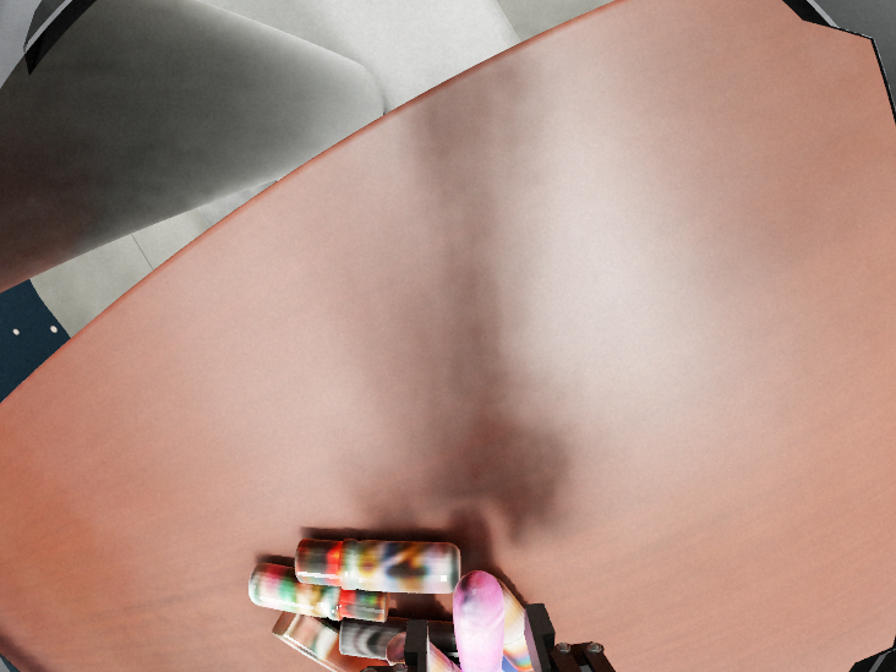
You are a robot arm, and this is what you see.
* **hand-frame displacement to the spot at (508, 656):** 1.9 cm to the right; 4.8 cm down; 3.8 cm forward
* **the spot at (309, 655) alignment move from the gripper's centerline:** 7.9 cm to the left; 5.6 cm down
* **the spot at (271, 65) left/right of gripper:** Left
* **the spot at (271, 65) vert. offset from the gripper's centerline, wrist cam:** 25.1 cm up
